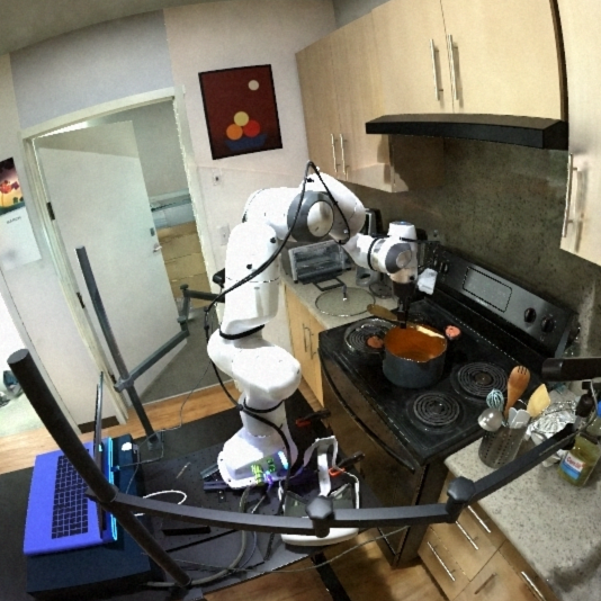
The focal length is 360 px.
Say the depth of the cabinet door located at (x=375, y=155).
Estimated at 4.7 ft.

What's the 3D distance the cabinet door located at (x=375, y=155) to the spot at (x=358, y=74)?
It comes to 1.2 ft.

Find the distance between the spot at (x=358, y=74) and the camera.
4.4 ft.

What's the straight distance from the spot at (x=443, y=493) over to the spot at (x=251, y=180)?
Somewhere around 6.1 ft.

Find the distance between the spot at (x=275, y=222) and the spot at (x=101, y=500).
1.9 ft

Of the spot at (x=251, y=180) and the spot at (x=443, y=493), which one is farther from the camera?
That would be the spot at (x=251, y=180).

